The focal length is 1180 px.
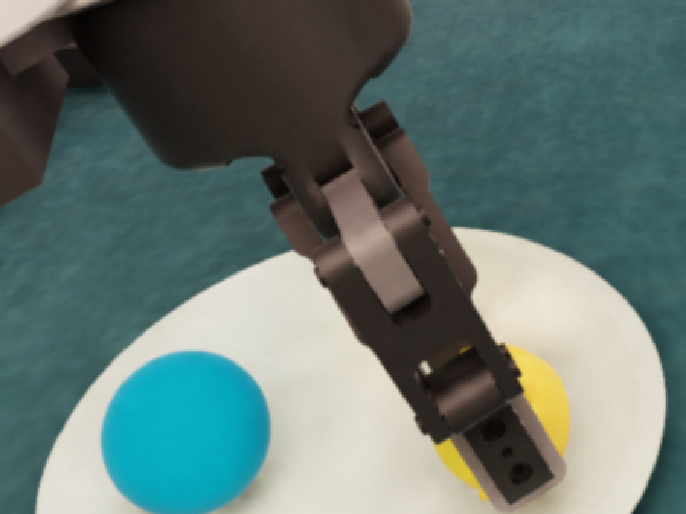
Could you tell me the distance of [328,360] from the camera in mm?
429

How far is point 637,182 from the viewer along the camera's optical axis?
1.554 ft

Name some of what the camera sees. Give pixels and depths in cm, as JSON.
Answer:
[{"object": "small blue ball", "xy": [151, 427], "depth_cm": 35.6}]

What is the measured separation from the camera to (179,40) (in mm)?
263

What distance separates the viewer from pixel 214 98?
26.9 cm

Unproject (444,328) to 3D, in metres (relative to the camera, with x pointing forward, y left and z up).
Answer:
(0.265, -0.023, -0.016)

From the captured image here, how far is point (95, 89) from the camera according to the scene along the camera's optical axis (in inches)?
26.69

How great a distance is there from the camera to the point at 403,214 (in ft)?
0.830

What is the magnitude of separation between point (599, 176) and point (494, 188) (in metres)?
0.045

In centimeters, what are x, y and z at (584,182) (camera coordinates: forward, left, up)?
(48.3, -10.0, 3.1)

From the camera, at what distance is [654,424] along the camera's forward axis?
1.131 ft

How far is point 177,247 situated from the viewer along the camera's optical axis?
0.521m

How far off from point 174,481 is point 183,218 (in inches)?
7.94
